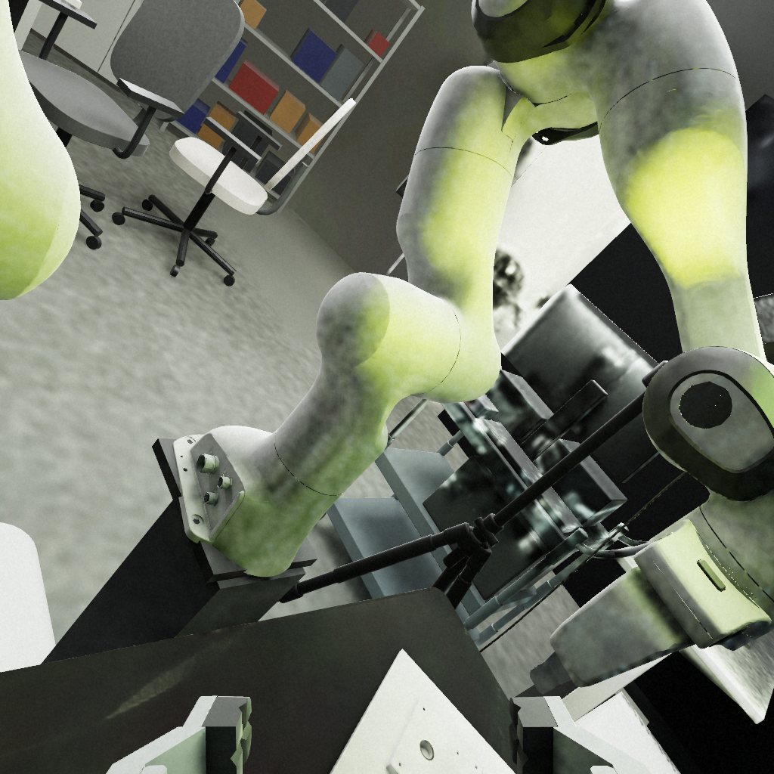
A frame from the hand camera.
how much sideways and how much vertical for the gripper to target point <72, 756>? left 24.3 cm / down 20.0 cm
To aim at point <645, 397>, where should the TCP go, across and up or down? right 19.6 cm / up 8.2 cm
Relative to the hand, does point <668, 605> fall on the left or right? right
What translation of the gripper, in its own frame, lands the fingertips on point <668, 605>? right 17.5 cm / down 4.1 cm / forward 17.9 cm
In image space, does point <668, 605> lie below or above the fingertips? above
